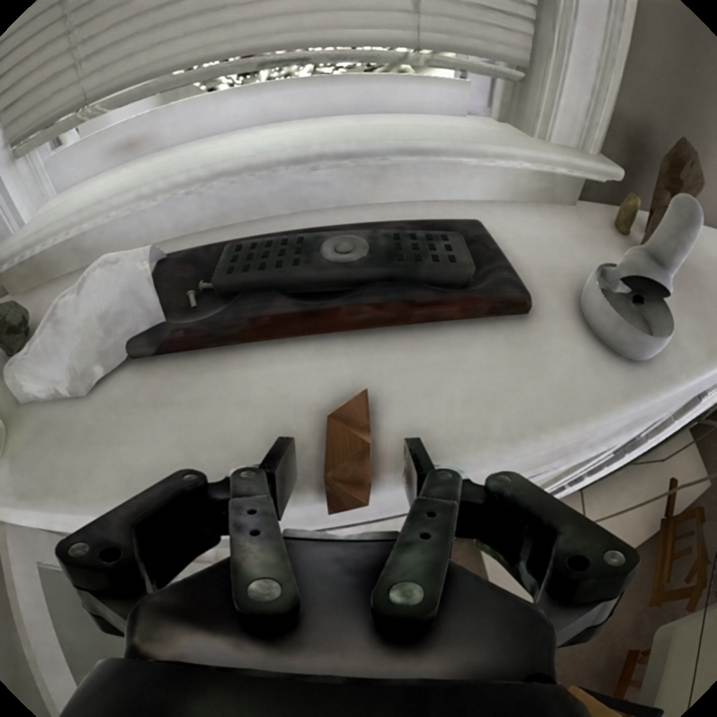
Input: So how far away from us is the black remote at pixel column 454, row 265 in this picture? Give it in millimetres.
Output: 217 millimetres.
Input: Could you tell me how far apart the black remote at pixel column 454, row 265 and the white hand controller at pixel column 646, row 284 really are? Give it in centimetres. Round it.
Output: 17 centimetres.
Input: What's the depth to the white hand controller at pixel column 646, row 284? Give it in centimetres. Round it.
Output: 19 centimetres.
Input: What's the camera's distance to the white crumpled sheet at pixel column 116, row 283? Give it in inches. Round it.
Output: 7 inches.
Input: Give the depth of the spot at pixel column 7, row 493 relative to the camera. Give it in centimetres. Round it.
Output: 14 centimetres.
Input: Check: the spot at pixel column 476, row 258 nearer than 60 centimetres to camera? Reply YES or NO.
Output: YES.
